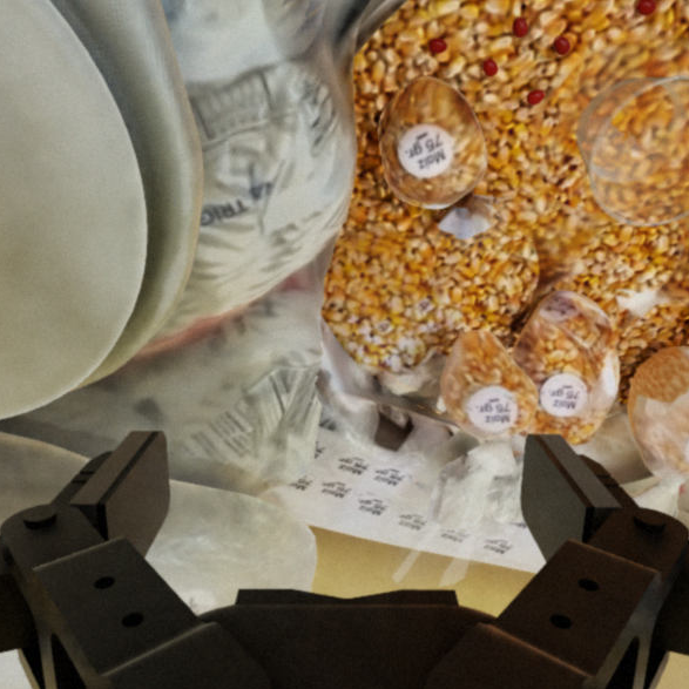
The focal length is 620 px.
Q1. Give me the direct distance from point x=59, y=32 to the clear plastic cup at pixel x=686, y=154.
A1. Roughly 334 mm.

Q2. From where this photo was taken, how far away is the clear plastic cup at pixel x=686, y=154?
A2. Roughly 346 mm.

Q3. What's the distance to point x=200, y=95 from the camera position?
A3. Roughly 196 mm.

